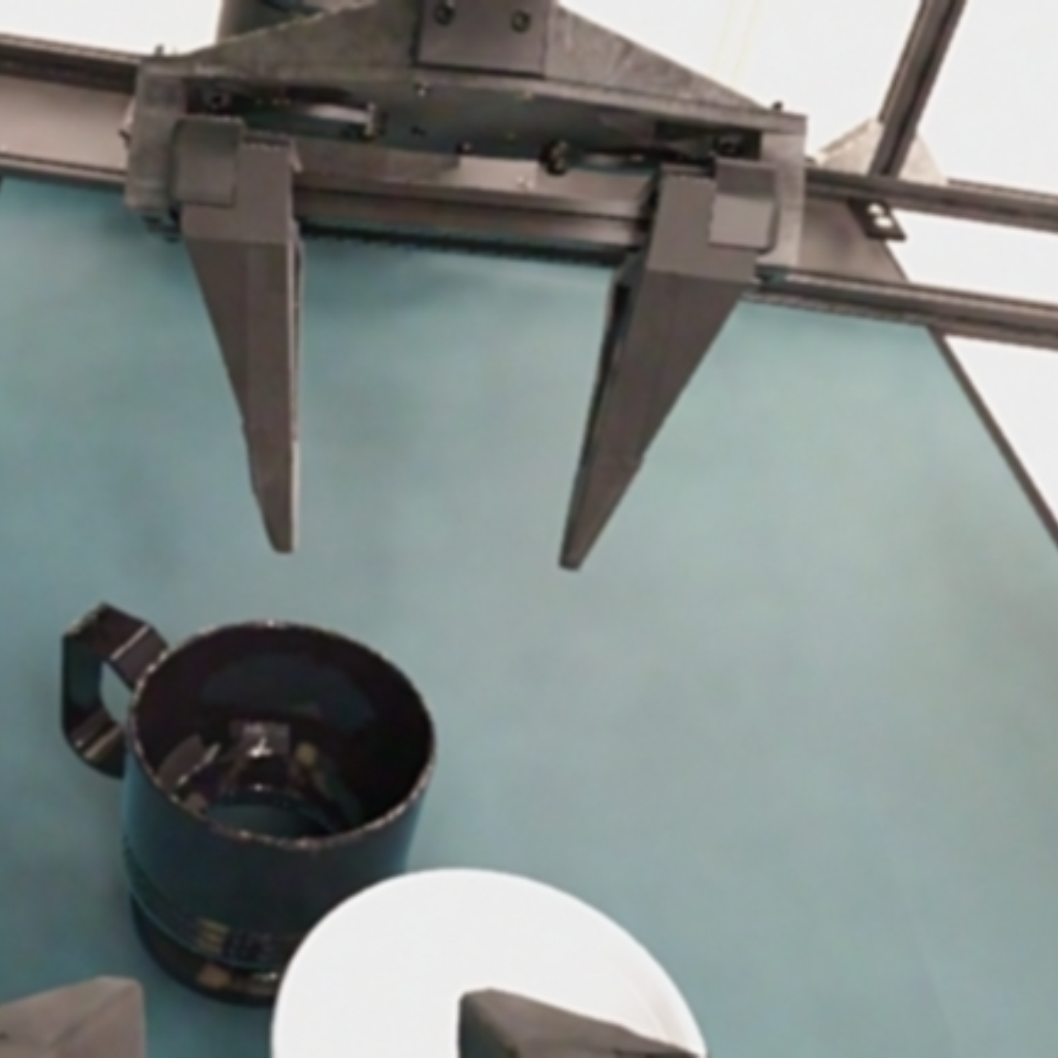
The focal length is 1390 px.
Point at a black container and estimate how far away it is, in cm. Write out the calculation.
Location: (300, 709)
Opposite edges: (218, 1001), (256, 619)
Span in the image = √((256 - 218)² + (1001 - 619)²) = 384 px
True span ≈ 9.4 cm
Depth = focal length · true span / span in the image = 1390 · 9.4 / 384 = 34.0 cm
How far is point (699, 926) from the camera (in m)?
0.382
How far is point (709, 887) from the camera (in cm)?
39.3
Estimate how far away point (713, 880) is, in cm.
39.6
